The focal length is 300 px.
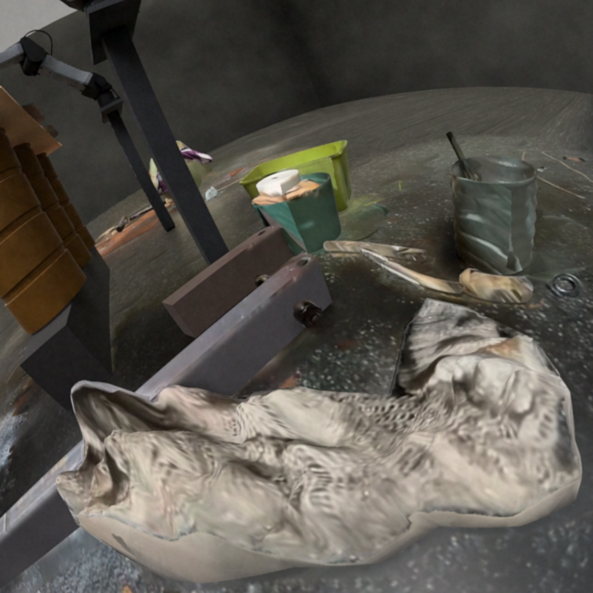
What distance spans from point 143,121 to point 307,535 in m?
0.541

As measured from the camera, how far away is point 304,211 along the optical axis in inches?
18.18

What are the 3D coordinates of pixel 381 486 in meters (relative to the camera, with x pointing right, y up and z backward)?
(0.053, -0.119, -0.154)

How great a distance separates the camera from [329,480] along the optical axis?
168 mm

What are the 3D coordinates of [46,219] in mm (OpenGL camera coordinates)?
(-461, 142, -396)

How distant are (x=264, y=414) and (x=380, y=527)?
0.125 meters

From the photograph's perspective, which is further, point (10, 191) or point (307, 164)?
point (307, 164)

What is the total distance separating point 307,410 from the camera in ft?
0.781

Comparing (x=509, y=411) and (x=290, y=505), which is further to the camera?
(x=290, y=505)

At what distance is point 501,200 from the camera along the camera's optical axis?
10.01 inches

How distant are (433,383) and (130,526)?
0.253 m

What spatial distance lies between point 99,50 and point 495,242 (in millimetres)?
681

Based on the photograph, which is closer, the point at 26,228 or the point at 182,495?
the point at 182,495

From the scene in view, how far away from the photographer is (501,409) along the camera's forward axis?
14.3cm

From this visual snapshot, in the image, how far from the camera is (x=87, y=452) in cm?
20.3

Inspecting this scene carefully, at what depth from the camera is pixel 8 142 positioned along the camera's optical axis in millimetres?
298

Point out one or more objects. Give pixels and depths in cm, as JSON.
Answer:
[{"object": "crumpled grey rag", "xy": [487, 381], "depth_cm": 15.9}, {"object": "grey-green cylindrical container", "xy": [490, 248], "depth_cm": 29.8}, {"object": "teal scrap tub", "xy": [312, 227], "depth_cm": 48.3}]

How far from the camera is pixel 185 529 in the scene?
0.485 ft
